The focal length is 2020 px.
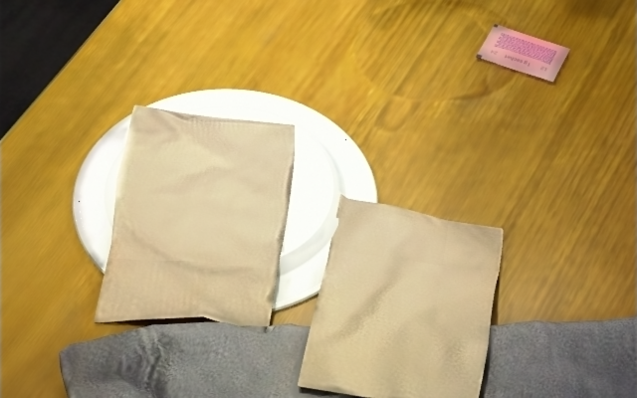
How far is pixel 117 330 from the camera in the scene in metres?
1.197

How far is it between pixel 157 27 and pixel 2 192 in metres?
0.176

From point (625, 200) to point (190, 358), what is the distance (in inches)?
11.92

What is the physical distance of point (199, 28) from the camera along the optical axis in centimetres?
137.1

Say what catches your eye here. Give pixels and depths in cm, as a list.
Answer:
- white plate (310, 206): 124.8 cm
- brown napkin (425, 303): 119.8 cm
- pink packet (510, 49): 135.9 cm

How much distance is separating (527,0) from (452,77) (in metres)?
0.094

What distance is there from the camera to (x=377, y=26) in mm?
1376

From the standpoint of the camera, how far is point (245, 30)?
4.496 feet

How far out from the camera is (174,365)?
1.163 m

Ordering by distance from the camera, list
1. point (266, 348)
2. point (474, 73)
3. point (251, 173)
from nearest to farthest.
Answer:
point (266, 348) → point (251, 173) → point (474, 73)

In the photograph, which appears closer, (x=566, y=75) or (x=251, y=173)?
(x=251, y=173)

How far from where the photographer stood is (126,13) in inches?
54.28

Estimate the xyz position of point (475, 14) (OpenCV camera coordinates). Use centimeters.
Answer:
(10.7, -12.6, 138.6)

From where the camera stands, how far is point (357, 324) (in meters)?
1.182

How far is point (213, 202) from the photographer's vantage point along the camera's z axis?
1245 millimetres

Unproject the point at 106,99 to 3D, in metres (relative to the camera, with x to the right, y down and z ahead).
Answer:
(-0.139, -0.065, 1.324)

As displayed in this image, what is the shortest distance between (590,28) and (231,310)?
35.0 cm

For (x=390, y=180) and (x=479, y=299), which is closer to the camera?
(x=479, y=299)
